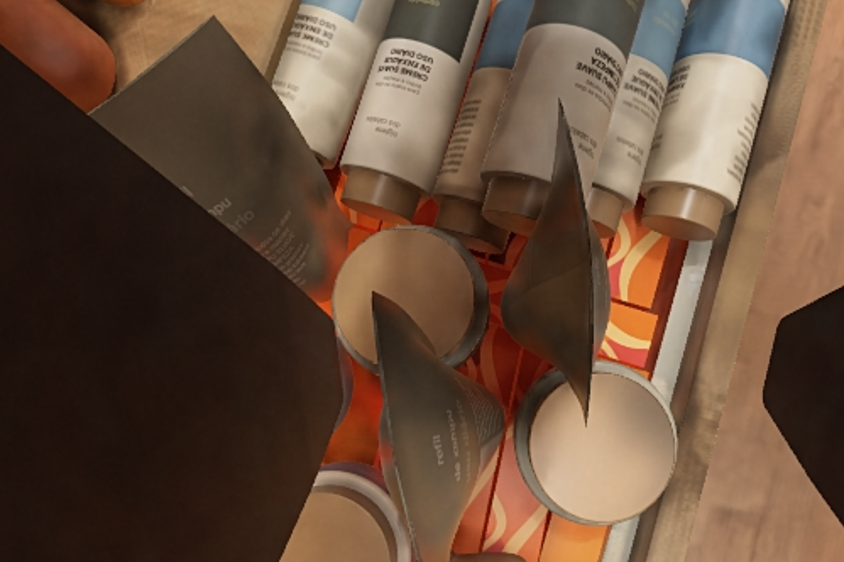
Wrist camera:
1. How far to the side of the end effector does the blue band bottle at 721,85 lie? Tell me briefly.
Maybe 122 mm right.
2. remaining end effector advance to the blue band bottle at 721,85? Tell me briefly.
I'd say 311 mm.
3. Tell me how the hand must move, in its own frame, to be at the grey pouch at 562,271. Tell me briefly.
You'd move 18 mm right, 58 mm down and 150 mm forward.
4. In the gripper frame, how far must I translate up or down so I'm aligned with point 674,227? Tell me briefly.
You'd move 94 mm down.
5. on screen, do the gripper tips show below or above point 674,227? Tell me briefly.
The gripper tips appear below point 674,227 in the photo.
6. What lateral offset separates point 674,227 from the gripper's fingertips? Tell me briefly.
Just about 100 mm right.
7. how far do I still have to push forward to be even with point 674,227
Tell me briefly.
Close to 293 mm.
